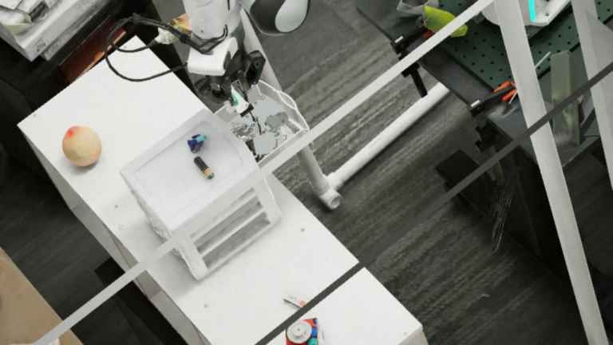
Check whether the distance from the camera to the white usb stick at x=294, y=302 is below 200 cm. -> No
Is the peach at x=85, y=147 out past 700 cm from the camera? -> No
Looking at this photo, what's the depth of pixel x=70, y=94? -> Around 411 cm
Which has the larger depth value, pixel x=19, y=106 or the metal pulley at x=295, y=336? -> Pixel x=19, y=106
